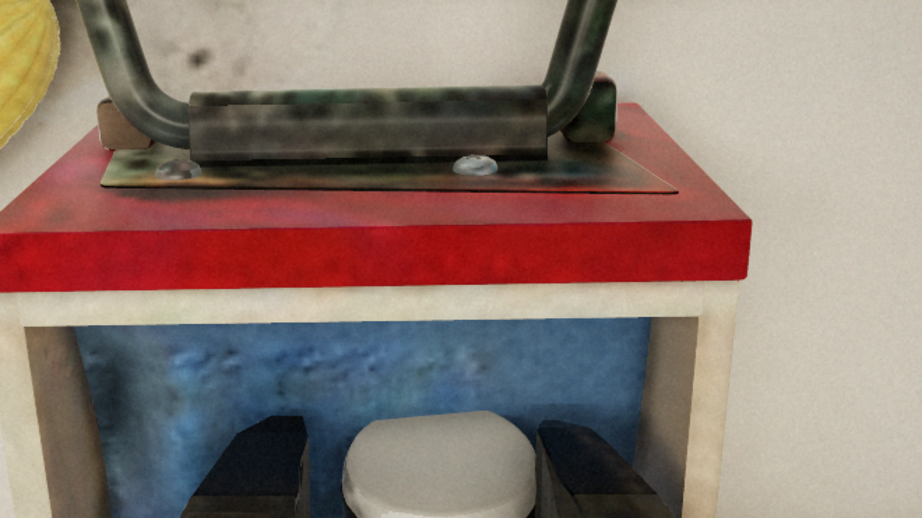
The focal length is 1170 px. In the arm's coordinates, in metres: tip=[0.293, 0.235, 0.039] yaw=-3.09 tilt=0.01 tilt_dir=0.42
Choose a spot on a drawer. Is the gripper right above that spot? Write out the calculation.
Drawer: at (432, 171)
Where the gripper would land: (421, 450)
Offset right in the picture ≈ 0.002 m
Offset up in the picture ≈ 0.053 m
Picture right, in the arm's axes = (cos(yaw), sin(yaw)) = (cos(-3.09), sin(-3.09)) = (-0.999, -0.052)
Picture up, in the arm's axes = (-sin(yaw), cos(yaw)) = (0.052, -0.999)
Move = offset right · picture right + offset up · picture up = 0.002 · (-0.999, -0.052) + 0.053 · (0.052, -0.999) = (0.001, -0.053) m
Goal = tip + move = (0.293, 0.235) + (0.001, -0.053) = (0.294, 0.182) m
Length of the move = √(0.001² + (-0.053)²) = 0.053 m
Lined up (within 0.02 m)? 0.053 ≥ 0.02, so no
